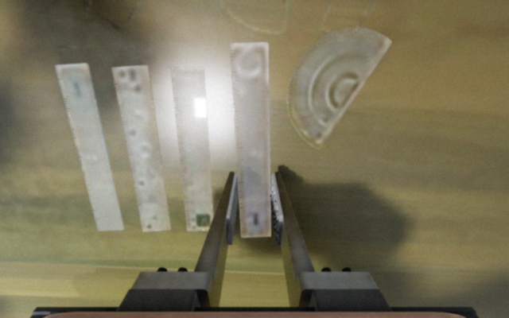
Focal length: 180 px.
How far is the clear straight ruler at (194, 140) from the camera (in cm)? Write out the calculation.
Physical size ≈ 15.8 cm
Edge pixels: (187, 66), (203, 231)
Size in the image = √((203 − 187)² + (231 − 66)²) = 166 px
Depth = focal length × physical size ÷ size in the image = 180 × 15.8 ÷ 166 = 17.1 cm
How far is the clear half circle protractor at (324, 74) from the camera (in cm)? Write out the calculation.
Physical size ≈ 5.9 cm
Edge pixels: (299, 58), (356, 96)
Size in the image = √((356 − 299)² + (96 − 58)²) = 69 px
Depth = focal length × physical size ÷ size in the image = 180 × 5.9 ÷ 69 = 15.4 cm
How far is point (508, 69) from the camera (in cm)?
15.3
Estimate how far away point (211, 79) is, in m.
0.154
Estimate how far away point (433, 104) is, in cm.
16.0
